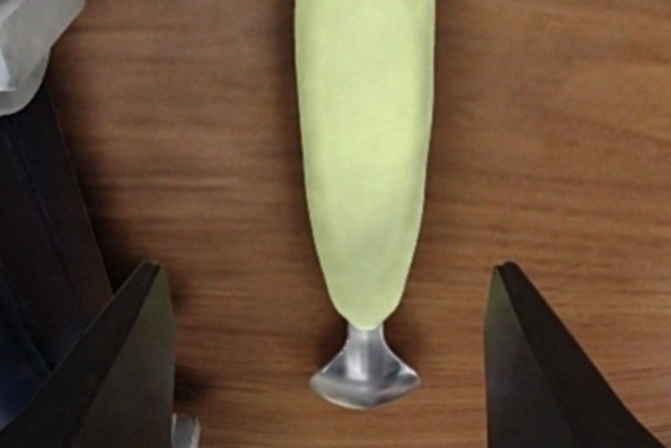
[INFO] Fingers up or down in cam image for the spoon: up
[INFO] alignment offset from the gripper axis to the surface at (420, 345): right by 2.3cm, down by 6.1cm
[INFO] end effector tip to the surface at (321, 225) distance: 3.1cm
